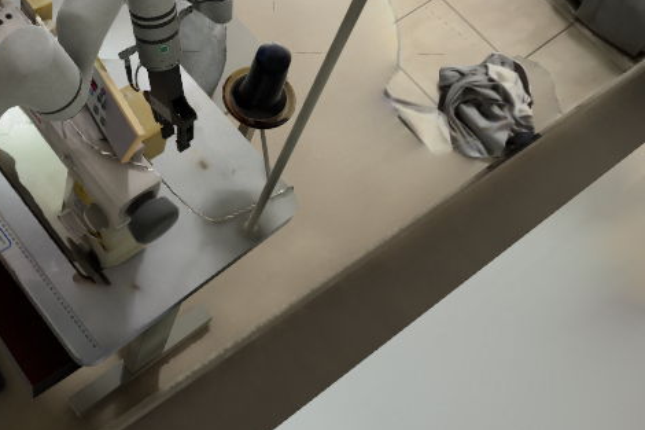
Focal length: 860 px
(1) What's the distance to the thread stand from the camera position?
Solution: About 1.0 metres from the camera.
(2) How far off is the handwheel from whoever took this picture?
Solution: Around 1.3 metres.
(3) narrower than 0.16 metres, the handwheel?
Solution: yes
